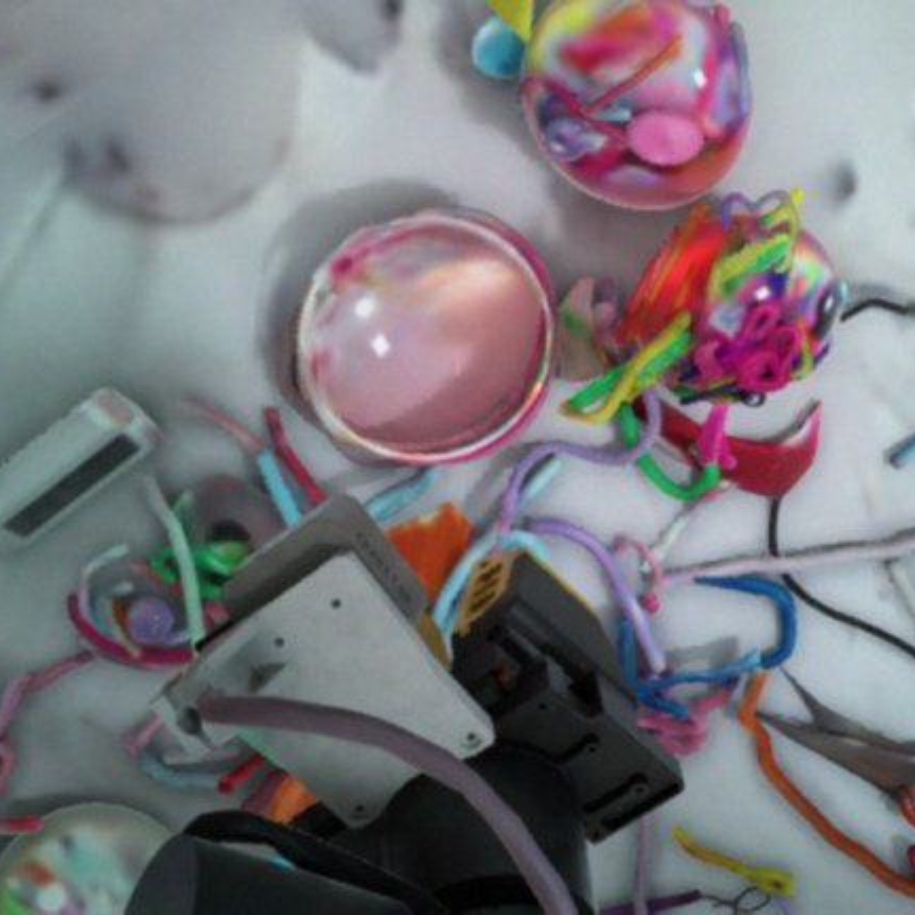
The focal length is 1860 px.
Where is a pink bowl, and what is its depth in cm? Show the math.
Location: (395, 367)
Edges: (408, 216), (426, 463)
Span in the image = sqrt((426 - 408)**2 + (463 - 216)**2) = 248 px
Actual span ~ 10.1 cm
Distance = focal length * actual span / span in the image = 1860 * 10.1 / 248 = 75.8 cm
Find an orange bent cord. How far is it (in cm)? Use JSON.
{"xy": [744, 710], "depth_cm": 77.6}
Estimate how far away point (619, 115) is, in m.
0.71
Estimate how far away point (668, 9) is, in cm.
71.4
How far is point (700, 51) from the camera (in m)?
0.71
